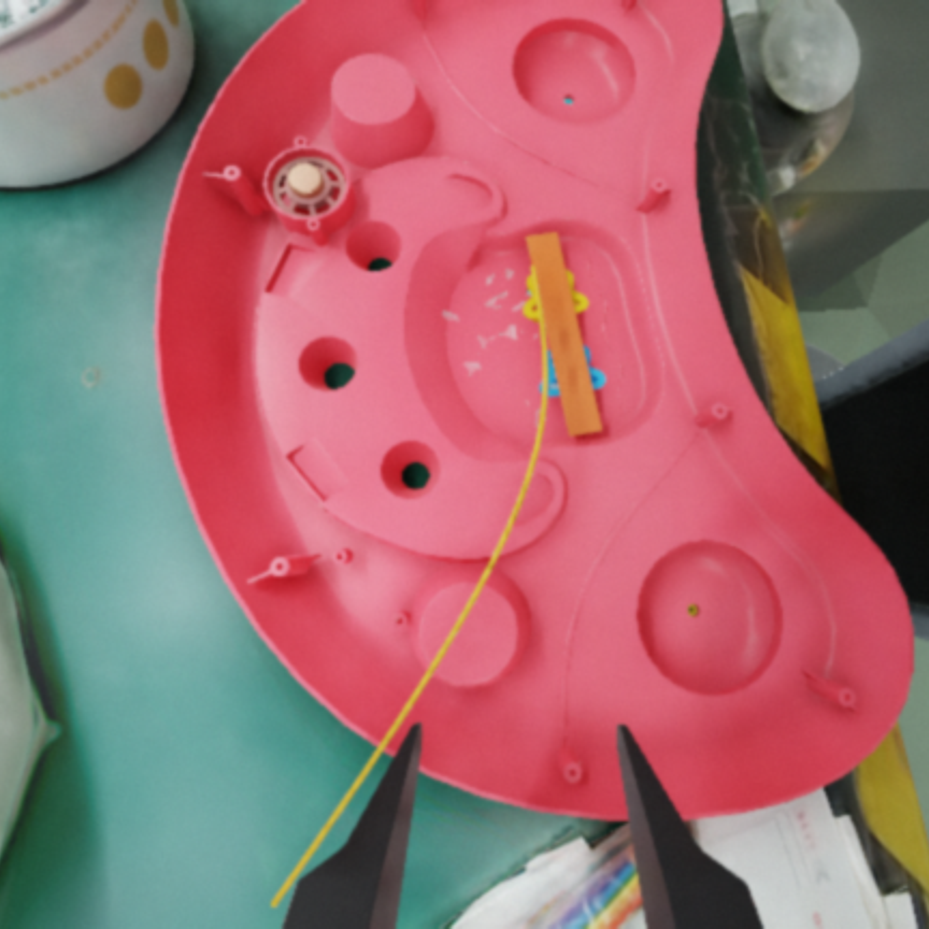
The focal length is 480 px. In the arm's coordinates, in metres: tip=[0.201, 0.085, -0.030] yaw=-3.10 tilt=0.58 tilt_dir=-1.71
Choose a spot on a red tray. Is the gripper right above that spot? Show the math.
Red tray: at (788, 635)
Where the gripper would land: (500, 672)
Error right in the image: about 0.106 m
Error up in the image: about 0.009 m
Image right, in the arm's axes = (cos(yaw), sin(yaw)) = (cos(-3.10), sin(-3.10)) = (-0.999, -0.042)
Image up, in the arm's axes = (-sin(yaw), cos(yaw)) = (0.042, -0.999)
Move = error right * image right + error up * image up = 0.106 * (-0.999, -0.042) + 0.009 * (0.042, -0.999) = (-0.106, -0.013) m
Goal = tip + move = (0.201, 0.085) + (-0.106, -0.013) = (0.095, 0.072) m
Length of the move = sqrt((-0.106)^2 + (-0.013)^2) = 0.107 m
Lined up (within 0.02 m)? 0.107 >= 0.02, so no
